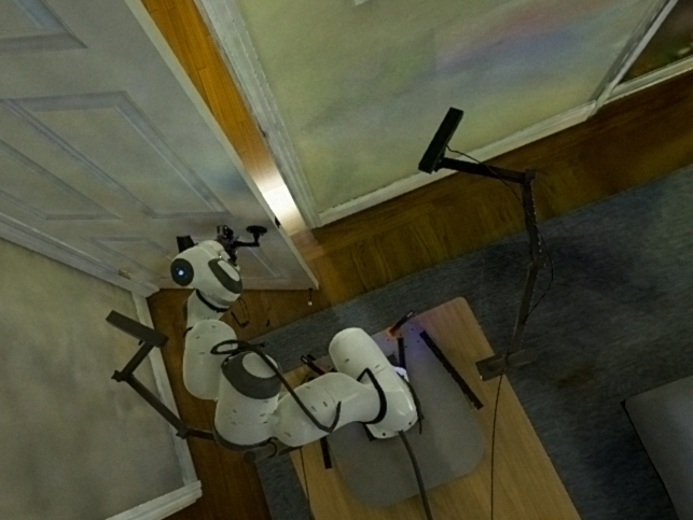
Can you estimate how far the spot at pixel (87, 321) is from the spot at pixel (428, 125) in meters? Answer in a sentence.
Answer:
The distance of the spot at pixel (428, 125) from the spot at pixel (87, 321) is about 1.49 m.
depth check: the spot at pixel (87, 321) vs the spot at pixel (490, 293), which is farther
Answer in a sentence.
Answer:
Seen from the camera, of the spot at pixel (87, 321) and the spot at pixel (490, 293) the further one is the spot at pixel (490, 293).
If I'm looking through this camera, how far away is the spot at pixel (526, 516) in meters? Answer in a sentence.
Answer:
The spot at pixel (526, 516) lies at roughly 1.39 m from the camera.
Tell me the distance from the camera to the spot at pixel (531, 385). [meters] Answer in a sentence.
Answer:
From the look of it, the spot at pixel (531, 385) is 2.20 m from the camera.
